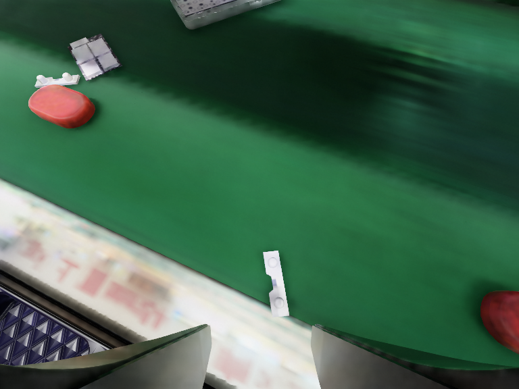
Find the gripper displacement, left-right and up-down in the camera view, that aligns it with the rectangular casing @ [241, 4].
Left 0.8 inches and up 8.4 inches
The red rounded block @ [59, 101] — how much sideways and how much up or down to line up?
Left 7.1 inches and up 4.1 inches
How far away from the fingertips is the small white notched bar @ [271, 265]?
Around 2.2 inches
